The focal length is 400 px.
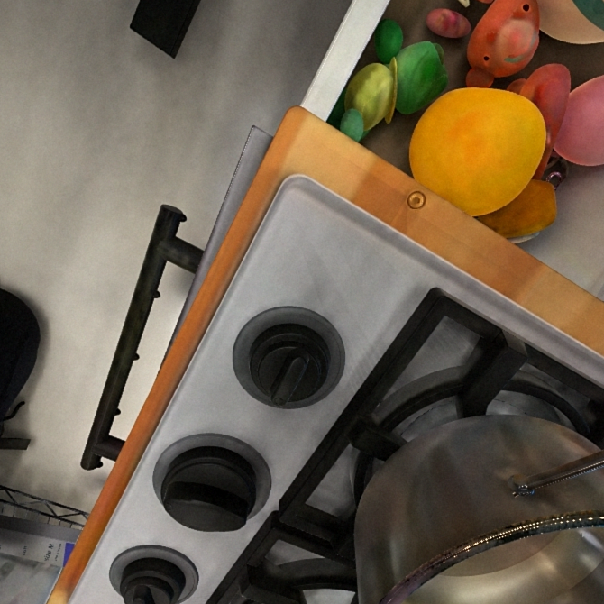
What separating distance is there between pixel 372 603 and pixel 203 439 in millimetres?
98

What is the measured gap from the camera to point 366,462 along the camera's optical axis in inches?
6.92

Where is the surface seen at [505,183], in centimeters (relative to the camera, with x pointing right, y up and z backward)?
(9.5, 5.5, -18.7)

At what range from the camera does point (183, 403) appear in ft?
0.595

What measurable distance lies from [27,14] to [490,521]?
2.818 feet

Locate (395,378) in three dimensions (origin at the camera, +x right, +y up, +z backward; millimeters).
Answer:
(39, -32, -166)

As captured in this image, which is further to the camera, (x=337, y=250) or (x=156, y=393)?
(x=156, y=393)

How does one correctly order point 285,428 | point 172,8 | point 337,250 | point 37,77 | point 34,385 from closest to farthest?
point 337,250 → point 285,428 → point 172,8 → point 37,77 → point 34,385

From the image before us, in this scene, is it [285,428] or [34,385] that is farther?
[34,385]

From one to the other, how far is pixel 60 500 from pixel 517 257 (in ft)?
3.771

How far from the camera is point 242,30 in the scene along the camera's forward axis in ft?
2.086

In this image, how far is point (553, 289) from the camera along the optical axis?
0.587 ft

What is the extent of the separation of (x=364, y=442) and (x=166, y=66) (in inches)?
27.35

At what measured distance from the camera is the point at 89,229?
0.735 meters

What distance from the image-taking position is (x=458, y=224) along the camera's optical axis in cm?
16.9

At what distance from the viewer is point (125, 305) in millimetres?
784

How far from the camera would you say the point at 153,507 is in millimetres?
202
